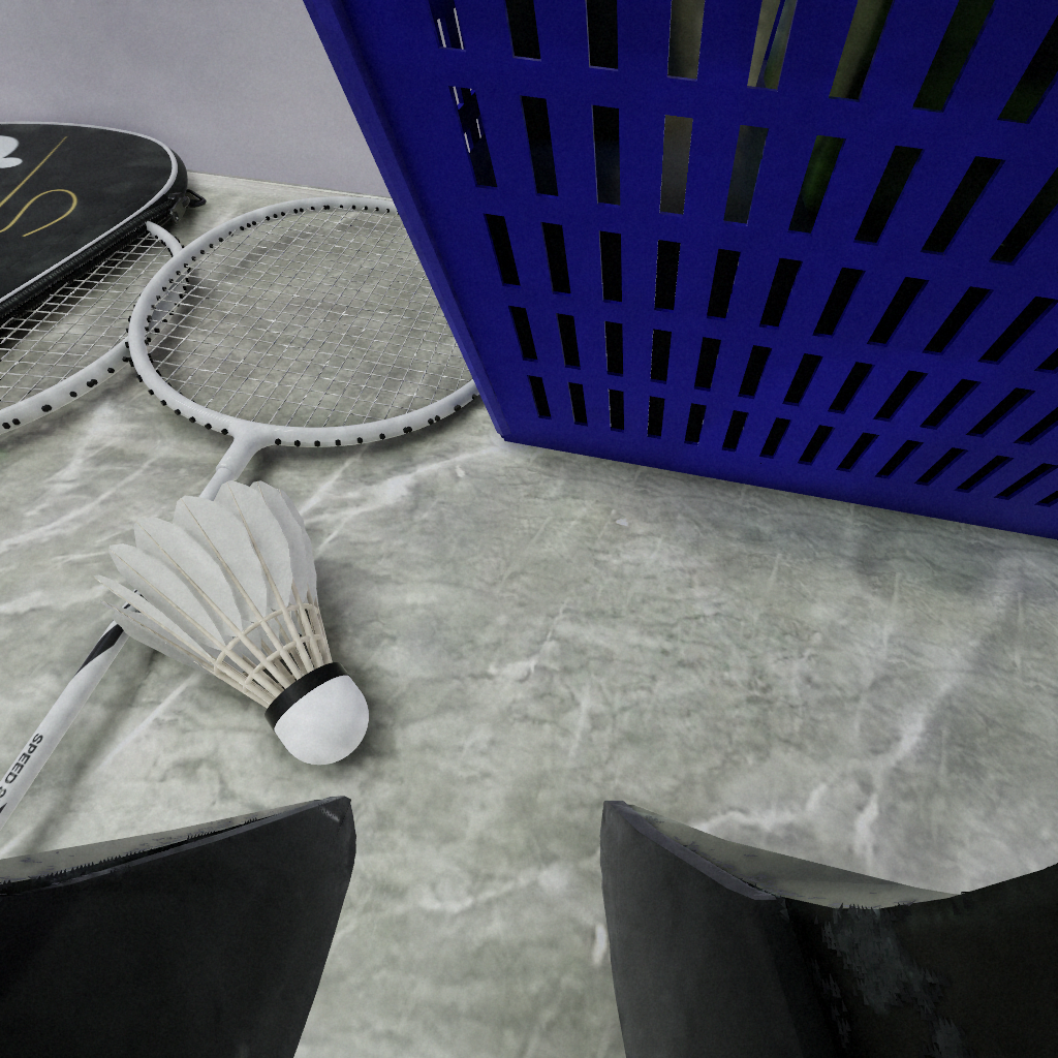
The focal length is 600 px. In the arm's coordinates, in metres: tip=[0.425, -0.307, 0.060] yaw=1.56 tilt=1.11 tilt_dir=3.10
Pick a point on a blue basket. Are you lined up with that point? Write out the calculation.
Blue basket: pixel (416, 120)
Where the gripper would land if lowered straight down: (477, 888)
Offset right in the picture ≈ -0.025 m
Offset up in the picture ≈ 0.163 m
Picture right, in the arm's axes = (cos(yaw), sin(yaw)) = (cos(1.56), sin(1.56)) = (0.011, 1.000)
Picture up, in the arm's axes = (-sin(yaw), cos(yaw)) = (-1.000, 0.011)
Move = offset right × picture right + offset up × picture up = -0.025 × (0.011, 1.000) + 0.163 × (-1.000, 0.011) = (-0.163, -0.023) m
Goal = tip + move = (0.425, -0.307) + (-0.163, -0.023) = (0.262, -0.330) m
Length of the move = √((-0.163)² + (-0.023)²) = 0.165 m
Lined up (within 0.02 m)? 0.165 ≥ 0.02, so no
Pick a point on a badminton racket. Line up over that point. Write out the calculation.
Badminton racket: pixel (252, 431)
Where the gripper would land if lowered straight down: (477, 888)
Offset right in the picture ≈ -0.108 m
Offset up in the picture ≈ 0.170 m
Picture right, in the arm's axes = (cos(yaw), sin(yaw)) = (cos(1.56), sin(1.56)) = (0.011, 1.000)
Picture up, in the arm's axes = (-sin(yaw), cos(yaw)) = (-1.000, 0.011)
Move = offset right × picture right + offset up × picture up = -0.108 × (0.011, 1.000) + 0.170 × (-1.000, 0.011) = (-0.171, -0.106) m
Goal = tip + move = (0.425, -0.307) + (-0.171, -0.106) = (0.254, -0.413) m
Length of the move = √((-0.171)² + (-0.106)²) = 0.201 m
Lined up before moving (within 0.02 m)? 0.201 ≥ 0.02, so no
